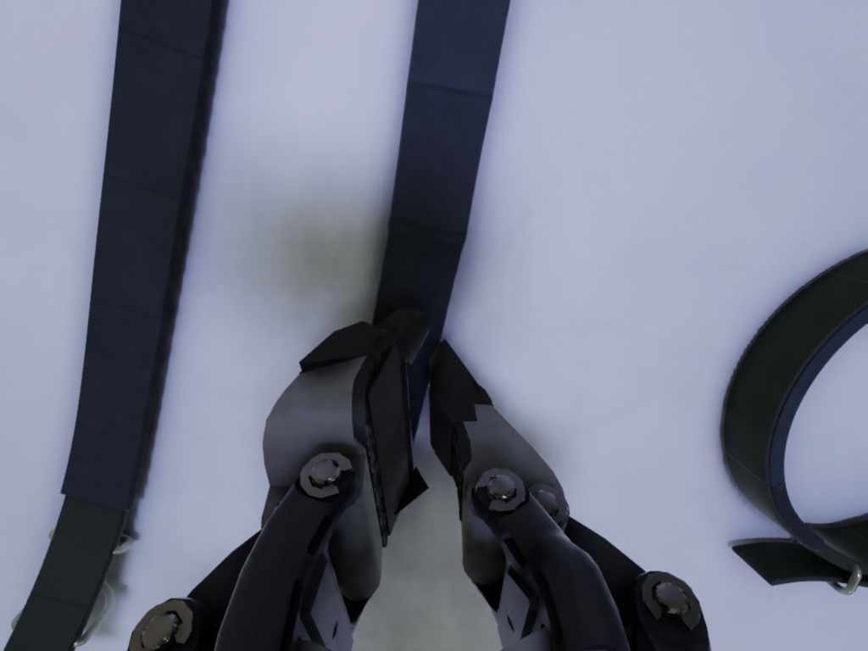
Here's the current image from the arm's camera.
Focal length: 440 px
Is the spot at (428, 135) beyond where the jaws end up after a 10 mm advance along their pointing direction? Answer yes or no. yes
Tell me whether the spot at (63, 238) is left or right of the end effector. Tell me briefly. Pretty sure it's left.
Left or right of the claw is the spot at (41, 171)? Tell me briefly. Pretty sure it's left.
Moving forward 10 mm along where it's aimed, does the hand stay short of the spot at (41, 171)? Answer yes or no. yes
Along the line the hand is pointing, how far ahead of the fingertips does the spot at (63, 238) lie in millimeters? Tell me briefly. About 21 mm.
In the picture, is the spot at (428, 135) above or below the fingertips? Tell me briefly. The spot at (428, 135) appears above the fingertips in the picture.
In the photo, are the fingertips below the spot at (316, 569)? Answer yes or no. No.
